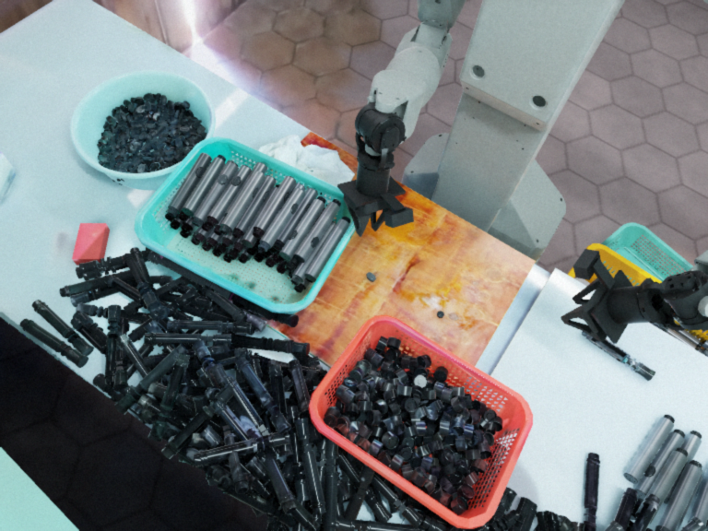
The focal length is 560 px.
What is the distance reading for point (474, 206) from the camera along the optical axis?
137.8cm

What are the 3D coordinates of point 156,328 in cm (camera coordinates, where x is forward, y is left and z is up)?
(103.1, 36.2, -11.6)

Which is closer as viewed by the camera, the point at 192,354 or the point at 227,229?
the point at 192,354

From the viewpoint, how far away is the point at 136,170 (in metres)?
1.250

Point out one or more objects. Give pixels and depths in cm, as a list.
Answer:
- light green bowl (158, 82): 131.6 cm
- green basket (627, 240): 205.3 cm
- red basket (378, 325): 104.9 cm
- black plastic tube (301, 455): 92.2 cm

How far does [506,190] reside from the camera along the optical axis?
127.3 centimetres

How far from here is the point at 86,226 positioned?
117.4 centimetres

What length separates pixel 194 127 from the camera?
1.328 meters

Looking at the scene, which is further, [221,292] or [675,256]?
[675,256]

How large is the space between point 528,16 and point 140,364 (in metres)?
0.875

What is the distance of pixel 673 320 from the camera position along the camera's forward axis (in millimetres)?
835

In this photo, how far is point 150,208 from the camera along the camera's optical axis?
3.638 feet

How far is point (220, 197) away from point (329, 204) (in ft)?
0.720

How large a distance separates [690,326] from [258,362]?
68.5 centimetres

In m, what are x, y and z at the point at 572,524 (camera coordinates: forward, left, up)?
(0.951, -0.368, -0.437)

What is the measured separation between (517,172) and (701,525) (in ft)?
2.372

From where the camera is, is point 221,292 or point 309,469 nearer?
point 309,469

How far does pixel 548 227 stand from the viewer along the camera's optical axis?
1.661 meters
